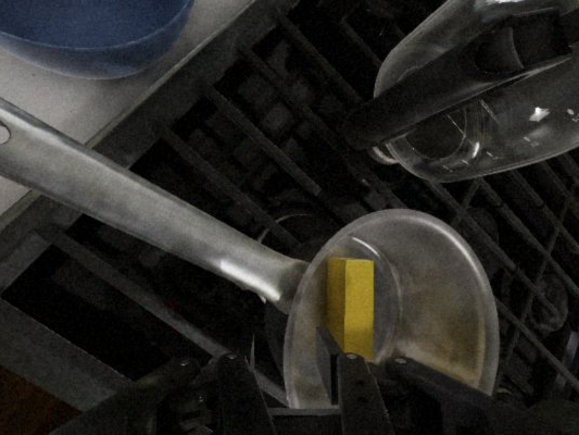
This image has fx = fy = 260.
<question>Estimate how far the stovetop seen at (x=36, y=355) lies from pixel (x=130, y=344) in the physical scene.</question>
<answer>6.2 centimetres</answer>
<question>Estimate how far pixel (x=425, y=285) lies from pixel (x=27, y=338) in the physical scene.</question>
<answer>28.3 centimetres</answer>
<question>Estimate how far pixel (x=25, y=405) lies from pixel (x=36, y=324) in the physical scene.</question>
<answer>113.4 centimetres</answer>
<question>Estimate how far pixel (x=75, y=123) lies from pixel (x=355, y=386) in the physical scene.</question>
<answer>25.6 centimetres</answer>
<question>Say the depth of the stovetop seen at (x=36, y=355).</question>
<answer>15.3 centimetres</answer>
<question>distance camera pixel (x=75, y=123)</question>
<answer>19.7 centimetres</answer>
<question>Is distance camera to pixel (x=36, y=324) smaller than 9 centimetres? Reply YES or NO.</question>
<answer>NO</answer>
